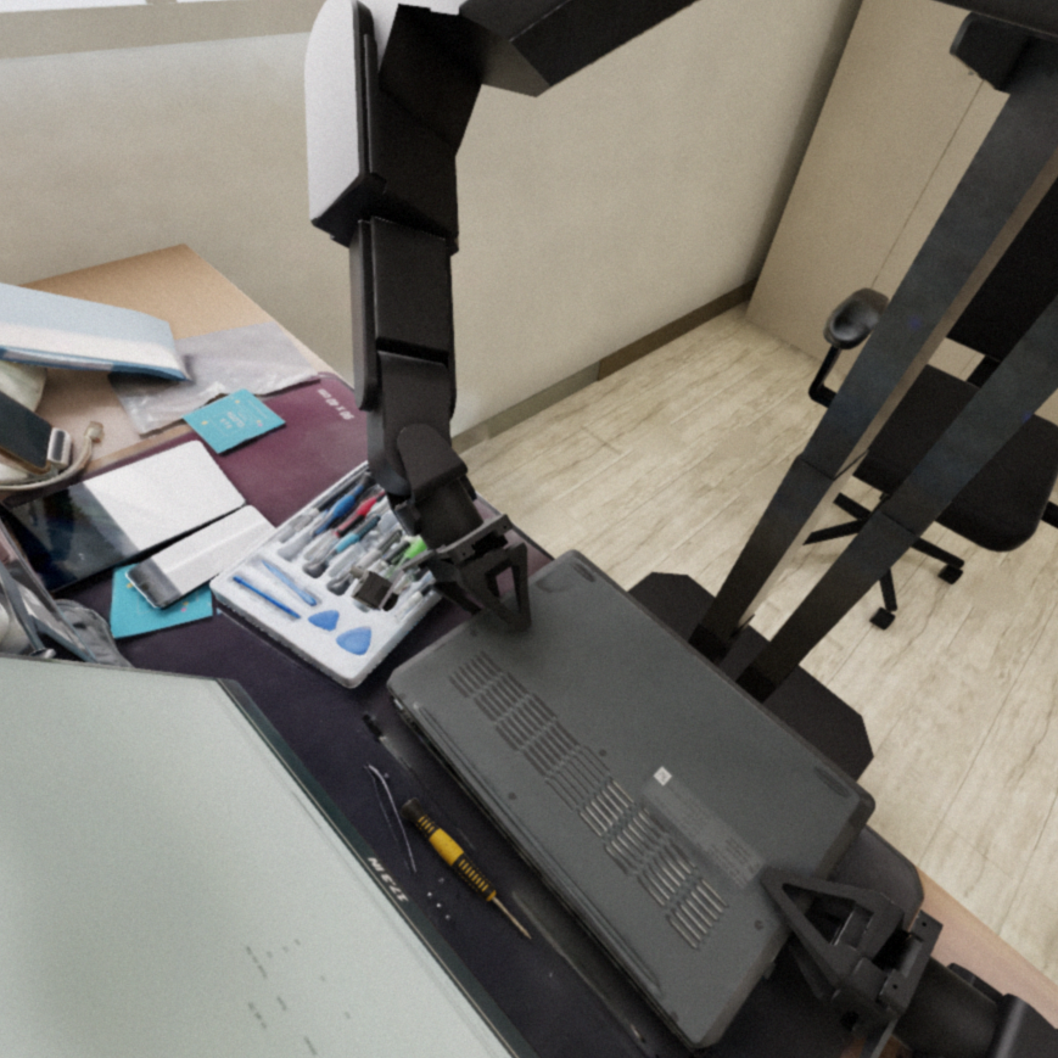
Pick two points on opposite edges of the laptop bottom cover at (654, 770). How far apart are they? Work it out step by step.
Actual size ≈ 23.5 cm
Opposite edges: (539, 870), (746, 692)
Size in the image = sqrt((746 - 539)^2 + (870 - 692)^2) = 273 px
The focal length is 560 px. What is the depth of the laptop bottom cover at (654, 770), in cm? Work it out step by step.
Distance = focal length * actual size / size in the image = 560 * 23.5 / 273 = 48.2 cm
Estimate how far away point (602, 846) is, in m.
0.424
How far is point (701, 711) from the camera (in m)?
0.494
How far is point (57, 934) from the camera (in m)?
0.204
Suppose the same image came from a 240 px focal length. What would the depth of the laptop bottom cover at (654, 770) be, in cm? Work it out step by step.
Distance = focal length * actual size / size in the image = 240 * 23.5 / 273 = 20.7 cm
